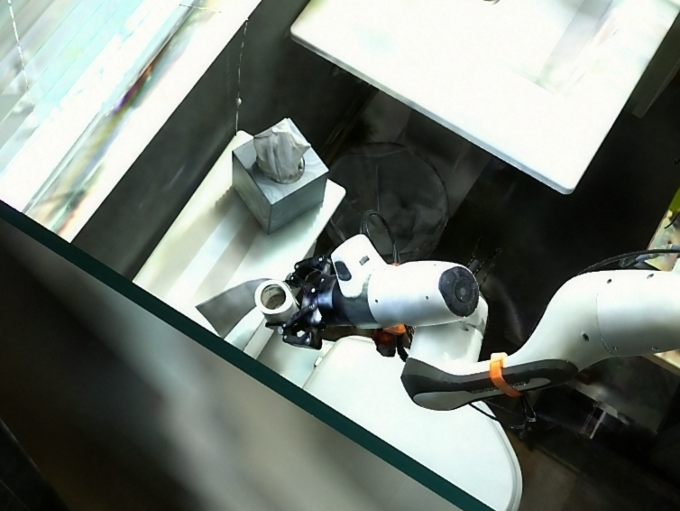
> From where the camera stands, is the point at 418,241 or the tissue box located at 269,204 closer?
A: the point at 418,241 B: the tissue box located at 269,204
B
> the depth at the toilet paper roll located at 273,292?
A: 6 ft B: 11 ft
A
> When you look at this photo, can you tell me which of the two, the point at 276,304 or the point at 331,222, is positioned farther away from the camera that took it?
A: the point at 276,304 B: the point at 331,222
B
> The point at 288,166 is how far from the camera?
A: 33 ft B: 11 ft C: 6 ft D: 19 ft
C
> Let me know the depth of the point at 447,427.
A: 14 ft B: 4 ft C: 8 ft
C
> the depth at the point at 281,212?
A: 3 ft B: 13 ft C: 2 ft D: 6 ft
D
